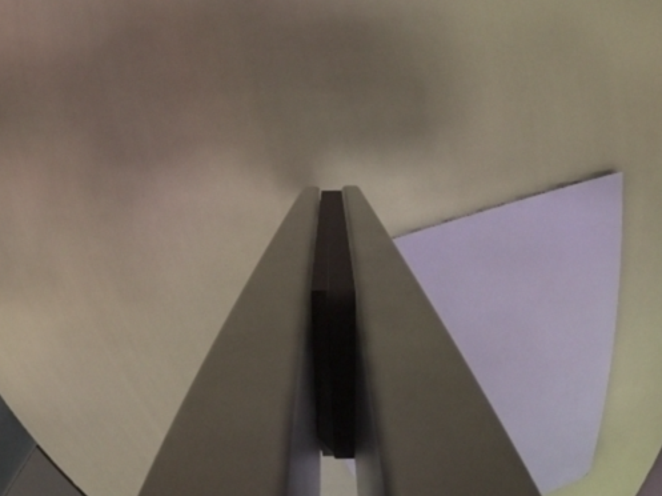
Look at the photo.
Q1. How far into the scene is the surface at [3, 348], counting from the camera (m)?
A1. 0.190 metres

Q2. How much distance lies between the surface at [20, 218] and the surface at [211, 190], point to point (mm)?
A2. 123 millimetres

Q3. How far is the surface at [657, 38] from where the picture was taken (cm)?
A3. 12.2 centimetres

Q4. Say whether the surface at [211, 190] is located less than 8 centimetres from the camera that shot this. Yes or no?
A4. no

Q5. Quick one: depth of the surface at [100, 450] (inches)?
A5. 8.8 inches

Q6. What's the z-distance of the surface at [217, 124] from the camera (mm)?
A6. 146 millimetres

